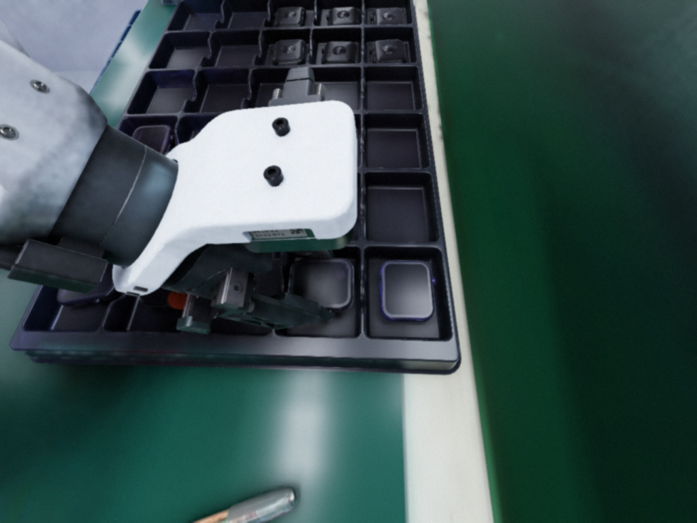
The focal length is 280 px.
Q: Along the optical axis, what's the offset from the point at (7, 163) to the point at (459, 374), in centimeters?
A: 12.5
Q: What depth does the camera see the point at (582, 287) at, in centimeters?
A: 22.0
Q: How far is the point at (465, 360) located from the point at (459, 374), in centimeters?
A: 1.1
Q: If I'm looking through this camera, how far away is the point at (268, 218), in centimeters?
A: 8.0
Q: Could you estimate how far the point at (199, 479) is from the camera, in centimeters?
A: 17.8
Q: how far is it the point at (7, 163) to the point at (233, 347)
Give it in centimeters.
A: 14.3
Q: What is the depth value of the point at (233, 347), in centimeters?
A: 18.8
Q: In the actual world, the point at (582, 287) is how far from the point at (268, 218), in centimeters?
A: 25.0
